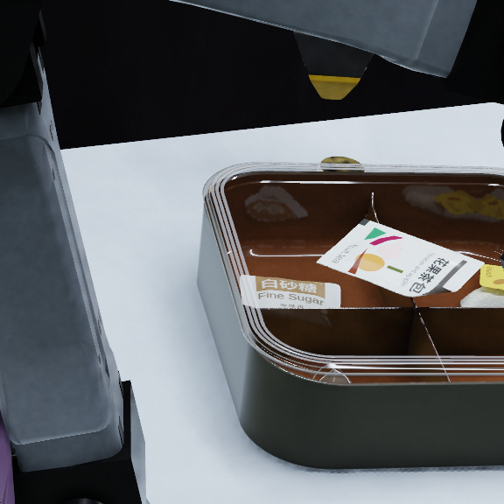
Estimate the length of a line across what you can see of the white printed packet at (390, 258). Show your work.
Real size ≈ 8.6 cm
Edges: (340, 240), (462, 286)
Apparent size = √((462 − 340)² + (286 − 240)²) = 130 px
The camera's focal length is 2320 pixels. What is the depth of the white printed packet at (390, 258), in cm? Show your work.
Depth = focal length × real size ÷ apparent size = 2320 × 8.6 ÷ 130 = 153.5 cm
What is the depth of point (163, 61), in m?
2.683
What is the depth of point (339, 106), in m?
2.814
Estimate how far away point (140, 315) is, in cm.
151.6
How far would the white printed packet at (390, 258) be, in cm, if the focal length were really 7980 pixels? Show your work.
Depth = focal length × real size ÷ apparent size = 7980 × 8.6 ÷ 130 = 527.9 cm
